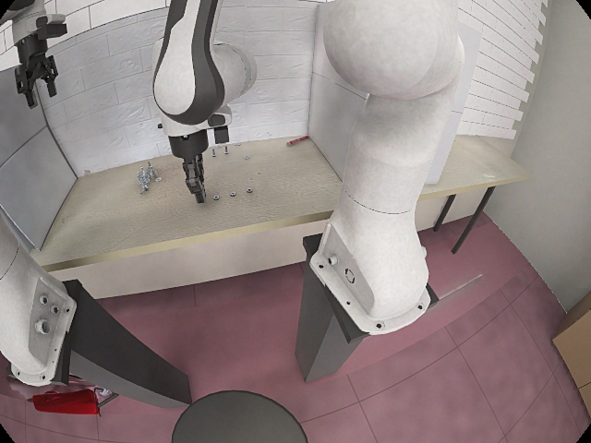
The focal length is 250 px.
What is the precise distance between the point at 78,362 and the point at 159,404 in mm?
546

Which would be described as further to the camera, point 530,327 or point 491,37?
point 530,327

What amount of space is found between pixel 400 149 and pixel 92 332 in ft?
2.017

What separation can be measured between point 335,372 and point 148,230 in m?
0.902

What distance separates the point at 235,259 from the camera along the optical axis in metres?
1.175

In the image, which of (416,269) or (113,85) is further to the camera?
(113,85)

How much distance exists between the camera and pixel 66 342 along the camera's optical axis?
24.4 centimetres

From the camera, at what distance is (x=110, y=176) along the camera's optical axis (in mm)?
618

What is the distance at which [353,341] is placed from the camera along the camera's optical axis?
0.311 metres

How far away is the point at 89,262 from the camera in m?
0.402

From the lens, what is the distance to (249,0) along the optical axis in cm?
47.4

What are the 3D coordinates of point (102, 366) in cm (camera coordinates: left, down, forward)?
(39.4, 29.7, 33.0)

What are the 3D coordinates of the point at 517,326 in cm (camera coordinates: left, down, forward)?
(-135.7, 64.0, 97.3)

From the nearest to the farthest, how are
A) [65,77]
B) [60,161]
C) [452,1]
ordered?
[452,1], [65,77], [60,161]

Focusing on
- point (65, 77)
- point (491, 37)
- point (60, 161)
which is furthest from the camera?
point (491, 37)

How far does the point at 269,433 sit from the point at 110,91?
98.0 cm

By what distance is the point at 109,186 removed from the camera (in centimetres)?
57.7

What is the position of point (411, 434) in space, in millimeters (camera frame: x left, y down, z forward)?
(-477, 877, 666)

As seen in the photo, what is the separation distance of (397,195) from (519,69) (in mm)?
1616

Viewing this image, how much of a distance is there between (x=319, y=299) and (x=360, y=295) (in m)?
0.154

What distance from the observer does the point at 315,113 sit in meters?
0.719

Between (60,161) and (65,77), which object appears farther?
(60,161)

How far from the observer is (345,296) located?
35.0cm
